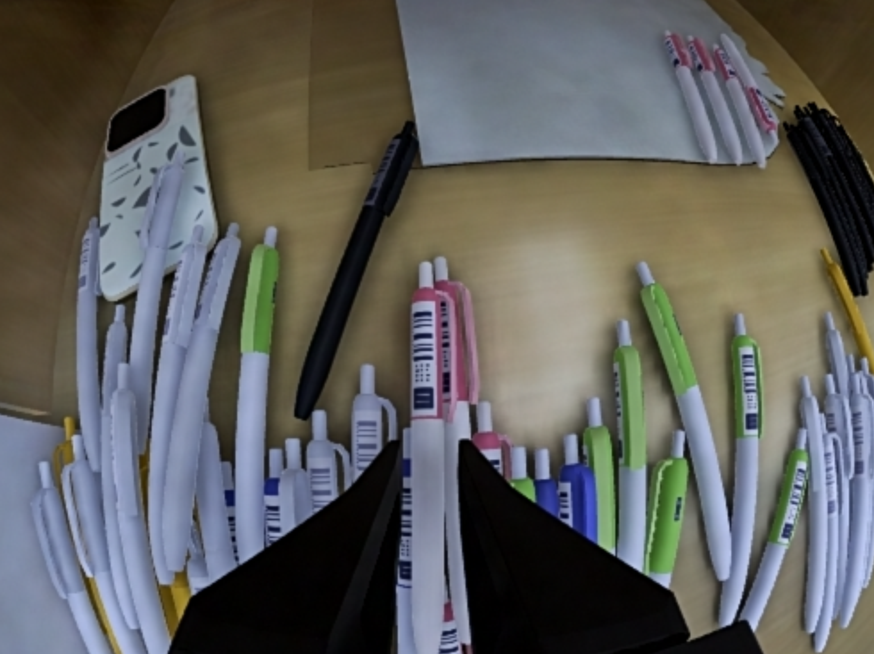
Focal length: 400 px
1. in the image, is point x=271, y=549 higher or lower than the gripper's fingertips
Lower
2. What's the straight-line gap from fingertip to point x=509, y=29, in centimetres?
Approx. 25.9 centimetres
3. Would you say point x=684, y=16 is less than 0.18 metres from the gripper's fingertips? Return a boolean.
False
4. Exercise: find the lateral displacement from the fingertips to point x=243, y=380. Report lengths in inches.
Left: 2.7 inches
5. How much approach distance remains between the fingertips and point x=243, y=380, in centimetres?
Approx. 3.1 centimetres
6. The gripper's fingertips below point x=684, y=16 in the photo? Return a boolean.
True
